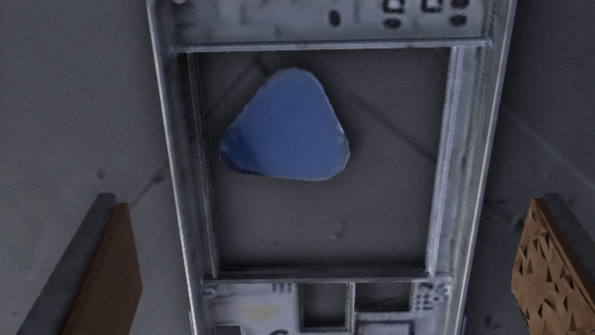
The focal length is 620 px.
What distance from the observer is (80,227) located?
0.12 m

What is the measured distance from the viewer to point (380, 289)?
17.4 centimetres

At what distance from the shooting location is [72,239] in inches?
4.64

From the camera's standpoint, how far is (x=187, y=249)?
154 millimetres

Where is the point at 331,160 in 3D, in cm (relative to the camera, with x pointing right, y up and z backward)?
(0.8, 0.2, -14.8)

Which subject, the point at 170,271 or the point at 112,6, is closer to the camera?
the point at 112,6

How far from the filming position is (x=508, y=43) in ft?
0.41

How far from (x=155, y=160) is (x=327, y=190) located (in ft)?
0.14

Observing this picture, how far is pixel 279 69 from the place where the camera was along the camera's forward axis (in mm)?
139

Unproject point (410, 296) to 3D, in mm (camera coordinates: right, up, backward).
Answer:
(31, -36, -172)

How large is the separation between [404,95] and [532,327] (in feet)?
0.19

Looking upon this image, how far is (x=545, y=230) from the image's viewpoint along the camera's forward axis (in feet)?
0.41

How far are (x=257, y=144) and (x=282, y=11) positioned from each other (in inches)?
1.26

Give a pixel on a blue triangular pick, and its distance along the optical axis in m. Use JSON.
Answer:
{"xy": [269, 145], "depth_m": 0.146}

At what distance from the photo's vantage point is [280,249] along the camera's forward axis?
16.7cm

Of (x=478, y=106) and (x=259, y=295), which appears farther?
(x=259, y=295)

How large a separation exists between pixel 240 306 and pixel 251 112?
61 mm

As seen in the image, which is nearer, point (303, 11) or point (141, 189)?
point (303, 11)
